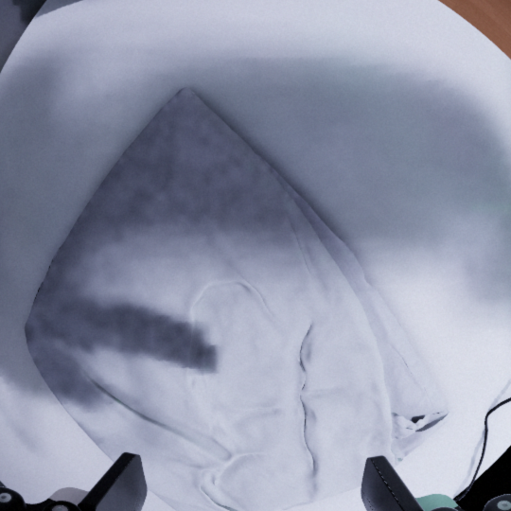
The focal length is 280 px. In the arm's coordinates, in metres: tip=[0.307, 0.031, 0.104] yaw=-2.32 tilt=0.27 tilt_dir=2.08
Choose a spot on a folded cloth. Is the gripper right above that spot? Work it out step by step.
Folded cloth: pixel (194, 366)
Spot straight below the gripper: (268, 367)
Gap right in the picture ≈ -0.052 m
Gap up in the picture ≈ -0.001 m
Picture right, in the arm's axes = (cos(yaw), sin(yaw)) = (cos(-2.32), sin(-2.32)) = (-0.681, -0.732)
Picture up, in the arm's axes = (-sin(yaw), cos(yaw)) = (0.732, -0.681)
Move = gap right × picture right + gap up × picture up = -0.052 × (-0.681, -0.732) + (-0.001) × (0.732, -0.681) = (0.035, 0.039) m
New position = tip + move = (0.307, 0.031) + (0.035, 0.039) = (0.342, 0.070) m
Distance to move = √(0.035² + 0.039²) = 0.052 m
Lined up (within 0.02 m)? 0.052 ≥ 0.02, so no
